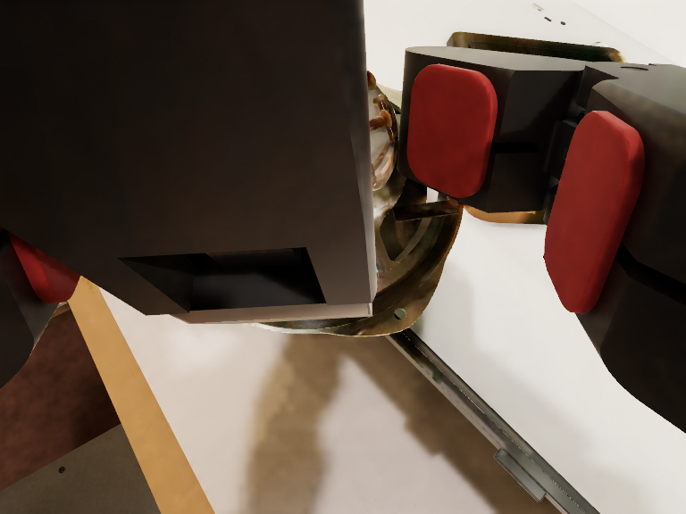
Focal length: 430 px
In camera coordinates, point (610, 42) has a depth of 0.329 meters.
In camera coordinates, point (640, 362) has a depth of 0.065 meters.
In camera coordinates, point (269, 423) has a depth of 0.266 meters.
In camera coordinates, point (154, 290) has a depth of 0.066 meters.
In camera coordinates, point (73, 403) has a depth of 1.183 meters.
